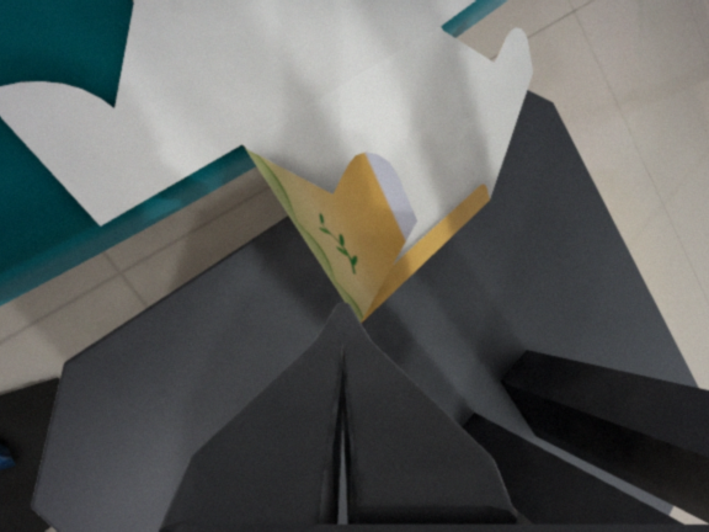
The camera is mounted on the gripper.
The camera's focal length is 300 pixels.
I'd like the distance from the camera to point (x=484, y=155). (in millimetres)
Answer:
Depth: 217 millimetres.
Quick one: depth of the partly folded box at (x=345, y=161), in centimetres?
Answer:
That's 15.9 centimetres.
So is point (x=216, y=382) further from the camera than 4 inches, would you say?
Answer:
yes
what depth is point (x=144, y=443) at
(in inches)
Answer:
It's 7.8 inches away.
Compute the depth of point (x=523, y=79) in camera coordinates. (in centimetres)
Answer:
I'd estimate 21.2 centimetres.
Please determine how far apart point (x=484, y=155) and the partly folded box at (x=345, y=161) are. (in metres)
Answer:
Roughly 0.116 metres in a straight line.
